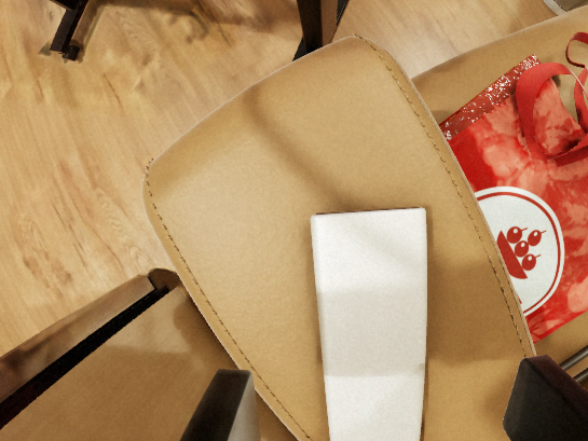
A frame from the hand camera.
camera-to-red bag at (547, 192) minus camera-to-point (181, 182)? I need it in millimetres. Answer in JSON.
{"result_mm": 165}

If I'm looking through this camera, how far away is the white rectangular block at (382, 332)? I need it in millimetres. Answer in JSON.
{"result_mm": 92}

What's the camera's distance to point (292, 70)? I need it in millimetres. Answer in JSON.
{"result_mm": 101}

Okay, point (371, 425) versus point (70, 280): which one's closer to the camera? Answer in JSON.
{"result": "point (371, 425)"}

